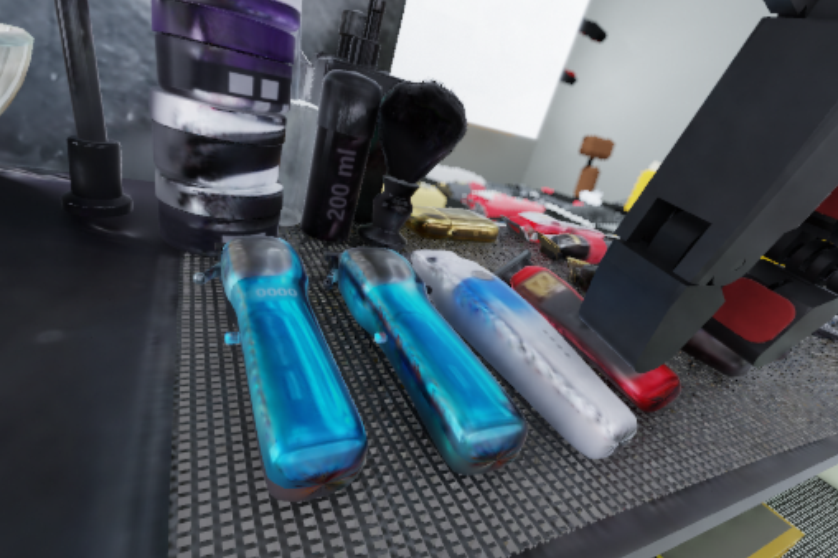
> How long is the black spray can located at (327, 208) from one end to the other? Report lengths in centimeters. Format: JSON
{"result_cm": 9.5}
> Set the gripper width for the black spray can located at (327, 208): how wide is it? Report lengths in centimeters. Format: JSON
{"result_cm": 4.7}
